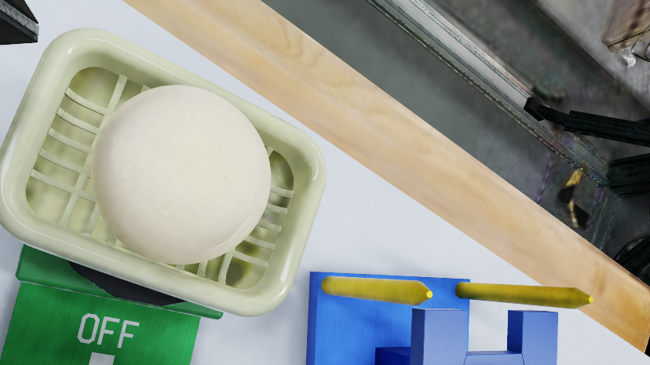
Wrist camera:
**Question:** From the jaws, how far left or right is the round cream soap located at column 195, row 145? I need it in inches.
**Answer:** Centering the tool tip on the round cream soap located at column 195, row 145 calls for a sideways translation of 1.8 inches right.

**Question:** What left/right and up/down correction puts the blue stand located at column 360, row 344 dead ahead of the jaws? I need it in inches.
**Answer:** The alignment correction needed for the blue stand in the end effector's frame is 4.5 inches right and 3.4 inches down.

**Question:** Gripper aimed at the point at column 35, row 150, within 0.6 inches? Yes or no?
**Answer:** No.

